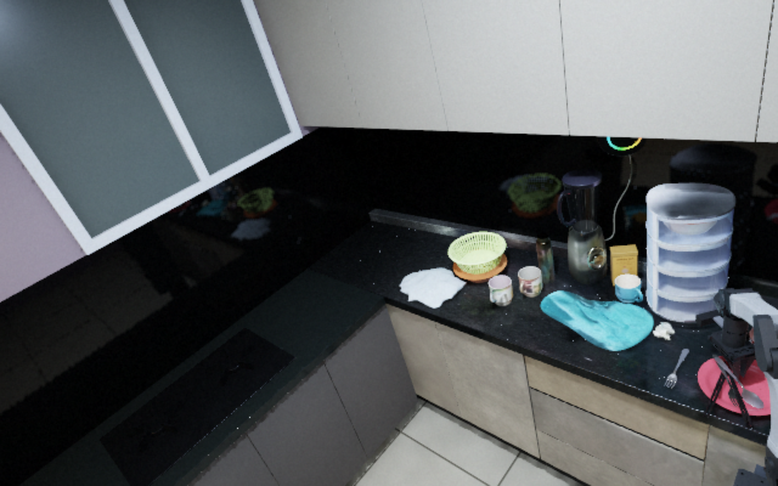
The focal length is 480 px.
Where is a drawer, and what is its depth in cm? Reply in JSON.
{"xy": [556, 382], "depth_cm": 177.7}
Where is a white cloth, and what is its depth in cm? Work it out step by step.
Position in the image: (430, 294)
Endpoints: (409, 301), (450, 270)
Size in the image = sqrt((450 - 409)^2 + (301 - 270)^2) = 51 px
True size: about 24.0 cm
Distance = focal length * true size / size in the image = 480 * 24.0 / 51 = 225.9 cm
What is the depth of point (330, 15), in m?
1.894
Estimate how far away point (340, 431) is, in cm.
223.4
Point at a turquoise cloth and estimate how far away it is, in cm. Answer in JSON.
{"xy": [620, 327], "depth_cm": 170.4}
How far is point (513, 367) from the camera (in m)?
1.904
